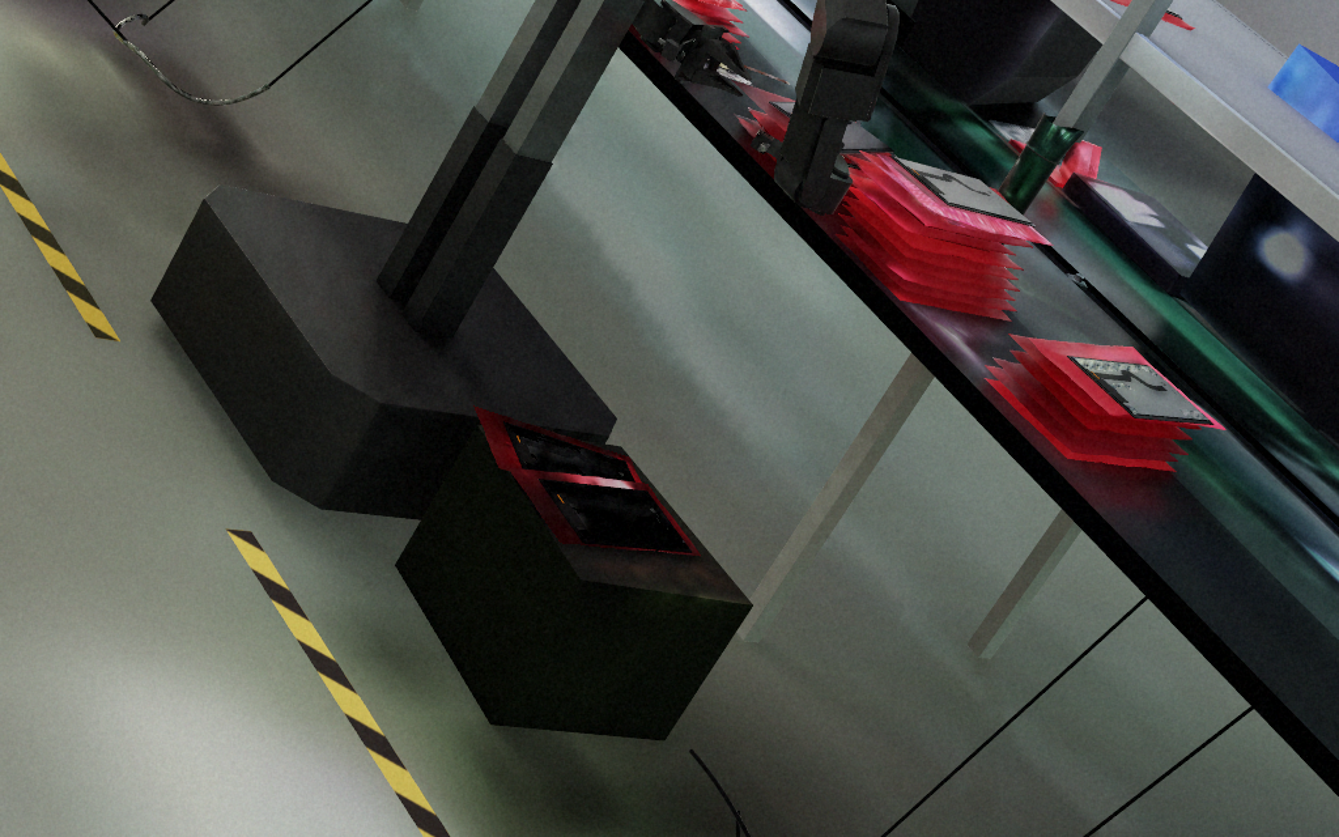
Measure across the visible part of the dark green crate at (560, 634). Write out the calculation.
Real span: about 50.3 cm
Opposite edges: (431, 503), (703, 682)
Span in pixels = sqrt((703 - 431)^2 + (682 - 503)^2) = 326 px
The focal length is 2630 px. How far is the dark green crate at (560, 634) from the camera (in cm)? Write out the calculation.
Distance = focal length * real span / span in pixels = 2630 * 50.3 / 326 = 405.8 cm
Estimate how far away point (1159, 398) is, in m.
3.84
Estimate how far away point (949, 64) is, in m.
5.22
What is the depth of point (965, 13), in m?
5.21
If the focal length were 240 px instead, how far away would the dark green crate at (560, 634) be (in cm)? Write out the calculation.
Distance = focal length * real span / span in pixels = 240 * 50.3 / 326 = 37.0 cm
